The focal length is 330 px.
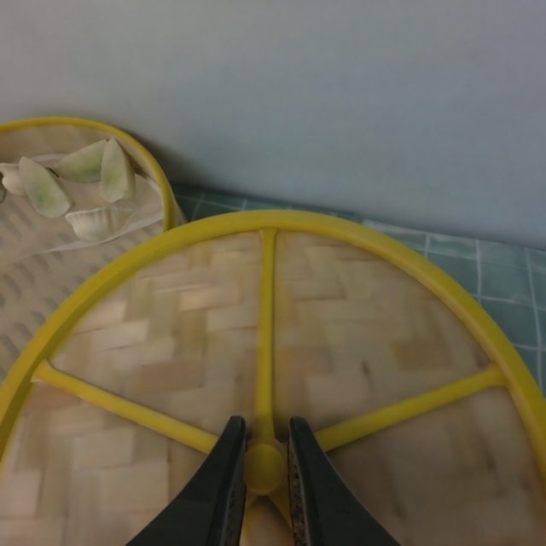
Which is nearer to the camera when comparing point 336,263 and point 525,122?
point 336,263

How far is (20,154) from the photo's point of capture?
1.087 ft

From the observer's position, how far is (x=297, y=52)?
0.709 ft

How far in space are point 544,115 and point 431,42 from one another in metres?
0.094

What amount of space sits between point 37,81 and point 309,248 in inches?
11.33

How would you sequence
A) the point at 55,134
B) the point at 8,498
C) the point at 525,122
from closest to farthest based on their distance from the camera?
the point at 8,498, the point at 525,122, the point at 55,134

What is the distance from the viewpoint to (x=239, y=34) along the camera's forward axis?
214 mm

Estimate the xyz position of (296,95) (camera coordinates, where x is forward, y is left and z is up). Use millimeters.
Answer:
(243, -17, 130)

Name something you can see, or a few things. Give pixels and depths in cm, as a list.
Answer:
- green dumpling [123,166]: 30.6 cm
- white dumpling [90,227]: 28.0 cm

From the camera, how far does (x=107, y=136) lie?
0.310 meters

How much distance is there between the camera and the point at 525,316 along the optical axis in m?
0.286

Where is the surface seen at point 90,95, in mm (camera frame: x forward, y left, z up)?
(286, 157, 153)

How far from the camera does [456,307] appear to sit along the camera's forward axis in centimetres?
16.9

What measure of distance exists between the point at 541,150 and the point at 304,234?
194 millimetres

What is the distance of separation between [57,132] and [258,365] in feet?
1.053

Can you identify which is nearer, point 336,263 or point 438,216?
point 336,263

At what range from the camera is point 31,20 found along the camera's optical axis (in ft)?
0.779

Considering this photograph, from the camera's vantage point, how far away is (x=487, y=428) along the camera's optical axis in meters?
0.142
